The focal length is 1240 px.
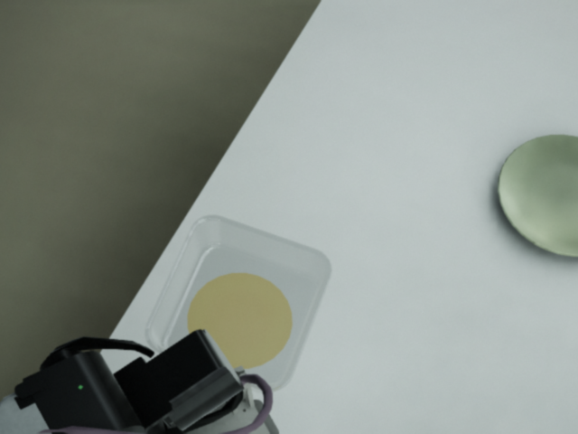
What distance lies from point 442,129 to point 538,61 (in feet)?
0.551

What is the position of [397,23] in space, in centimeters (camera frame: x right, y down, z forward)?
(13.9, -24.7, 157.2)

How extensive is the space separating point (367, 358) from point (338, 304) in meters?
0.071

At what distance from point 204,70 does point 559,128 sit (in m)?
1.049

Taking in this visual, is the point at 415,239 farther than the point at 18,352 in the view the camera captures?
No

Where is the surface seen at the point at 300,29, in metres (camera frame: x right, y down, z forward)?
(0.023, -0.375, 2.474)

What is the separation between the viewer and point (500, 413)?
1.327 meters

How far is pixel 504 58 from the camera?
155.4cm

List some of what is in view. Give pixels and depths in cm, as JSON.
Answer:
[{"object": "green saucer", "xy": [547, 173], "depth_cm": 147.0}]

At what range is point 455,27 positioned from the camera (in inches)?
61.95

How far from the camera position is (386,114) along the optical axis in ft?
4.934

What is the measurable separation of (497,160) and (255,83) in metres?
0.996

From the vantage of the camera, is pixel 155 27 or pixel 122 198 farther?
pixel 155 27

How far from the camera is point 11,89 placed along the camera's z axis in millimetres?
2369

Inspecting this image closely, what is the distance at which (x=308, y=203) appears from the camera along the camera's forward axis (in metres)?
1.438

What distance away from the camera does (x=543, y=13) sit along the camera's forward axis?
1.592 metres

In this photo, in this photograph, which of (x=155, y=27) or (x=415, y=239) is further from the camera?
(x=155, y=27)

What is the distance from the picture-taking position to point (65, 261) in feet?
7.218
